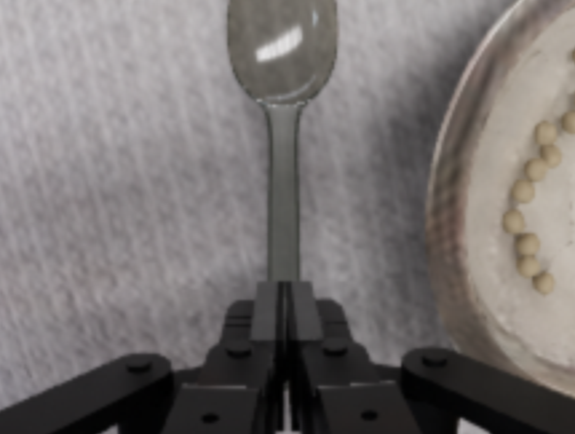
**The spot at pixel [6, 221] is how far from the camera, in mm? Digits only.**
176

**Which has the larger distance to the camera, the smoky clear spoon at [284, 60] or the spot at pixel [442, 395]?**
smoky clear spoon at [284, 60]

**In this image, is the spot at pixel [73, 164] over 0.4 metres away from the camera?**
no

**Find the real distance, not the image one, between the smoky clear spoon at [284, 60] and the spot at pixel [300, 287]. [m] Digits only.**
0.062

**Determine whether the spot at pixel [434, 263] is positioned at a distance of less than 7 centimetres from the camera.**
no

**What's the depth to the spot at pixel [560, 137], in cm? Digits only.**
15.1

